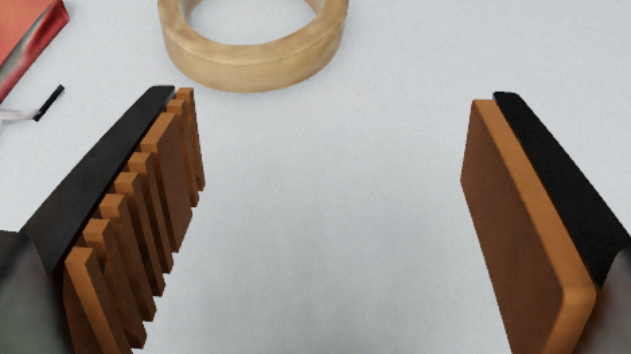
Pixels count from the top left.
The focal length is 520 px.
which way to nudge the arm for the tan ring at (304,58), left or right

left

Could you estimate how far pixel (38,124) is from the fingertips of the gripper in centimetres?

21.6 centimeters

